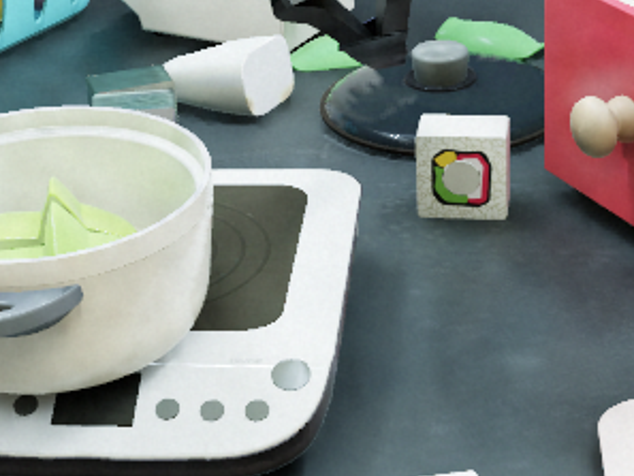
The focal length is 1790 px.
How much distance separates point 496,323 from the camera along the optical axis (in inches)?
26.59

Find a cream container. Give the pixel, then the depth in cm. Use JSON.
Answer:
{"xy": [52, 310], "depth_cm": 54.3}

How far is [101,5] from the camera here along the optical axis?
1004 mm

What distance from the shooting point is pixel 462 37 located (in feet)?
2.99

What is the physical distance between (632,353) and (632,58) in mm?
114

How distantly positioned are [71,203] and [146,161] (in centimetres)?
4.1

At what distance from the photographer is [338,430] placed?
2.027ft

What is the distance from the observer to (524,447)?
23.78 inches

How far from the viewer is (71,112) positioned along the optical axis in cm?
64.3

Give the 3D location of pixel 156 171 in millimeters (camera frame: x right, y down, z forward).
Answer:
(-57, -24, 635)

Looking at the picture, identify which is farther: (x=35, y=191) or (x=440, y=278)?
(x=440, y=278)

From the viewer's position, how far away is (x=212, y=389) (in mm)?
587

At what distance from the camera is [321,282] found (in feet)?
2.09

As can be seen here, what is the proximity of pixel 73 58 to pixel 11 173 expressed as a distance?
0.30 metres

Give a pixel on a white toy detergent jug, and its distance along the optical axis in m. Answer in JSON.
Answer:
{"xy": [201, 80], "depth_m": 0.849}

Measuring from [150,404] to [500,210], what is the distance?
0.713 feet

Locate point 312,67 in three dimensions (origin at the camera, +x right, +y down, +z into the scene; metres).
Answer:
(-0.002, -0.086, 0.900)
